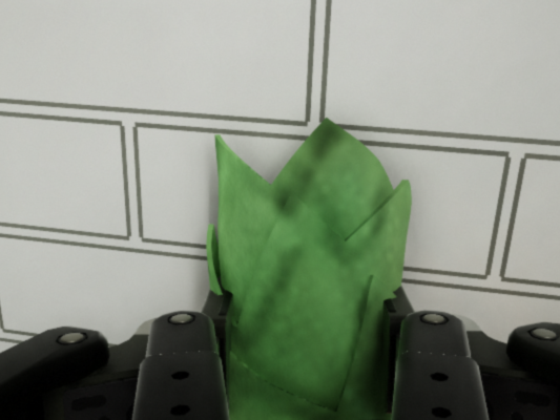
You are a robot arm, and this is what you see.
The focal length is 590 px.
Question: how about the surface at 109,224, is it farther than 13cm from the camera
Write 1 for yes and 0 for no.
Answer: 1

Question: Where along the depth axis is the surface at 539,113, counting from the camera in cm?
Answer: 13.5cm

Question: Looking at this photo, what's the depth of the surface at 46,152 in cm?
Answer: 16.4cm

Question: Depth of the surface at 341,56 from the viewer in cm?
Answer: 14.0cm

Question: Say the depth of the surface at 249,286. [cm]
Answer: 12.6cm

Question: i need the depth for the surface at 522,106
[cm]
Answer: 13.5cm

